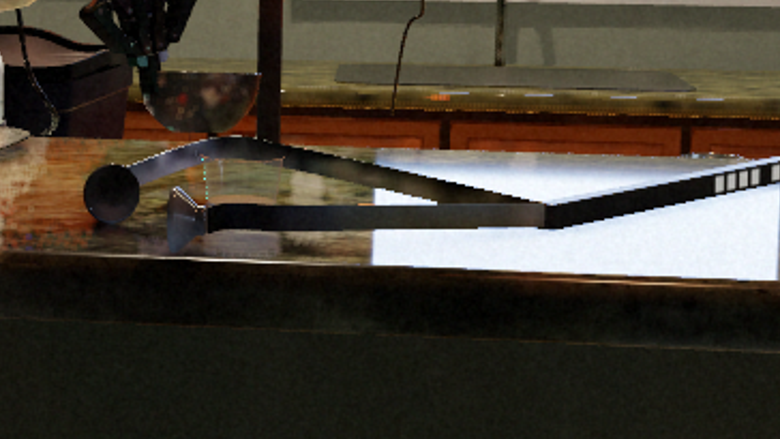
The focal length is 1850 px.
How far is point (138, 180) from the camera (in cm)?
114.2
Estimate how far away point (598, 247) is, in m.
1.053
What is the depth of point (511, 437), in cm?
127.7
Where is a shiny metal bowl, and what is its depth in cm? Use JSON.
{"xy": [215, 103], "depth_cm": 175.5}
